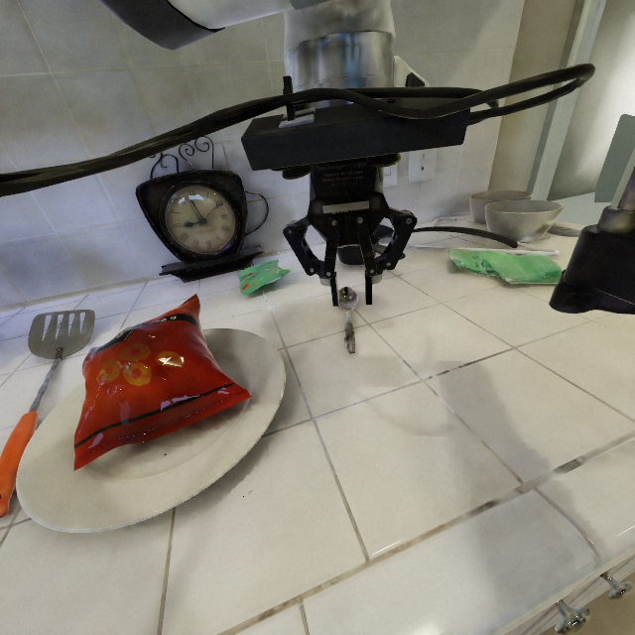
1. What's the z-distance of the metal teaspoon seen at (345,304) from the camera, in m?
0.400 m
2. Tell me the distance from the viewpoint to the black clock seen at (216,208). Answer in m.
0.510 m
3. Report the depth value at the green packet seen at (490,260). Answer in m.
0.448 m
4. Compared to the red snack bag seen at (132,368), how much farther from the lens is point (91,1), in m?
0.196 m
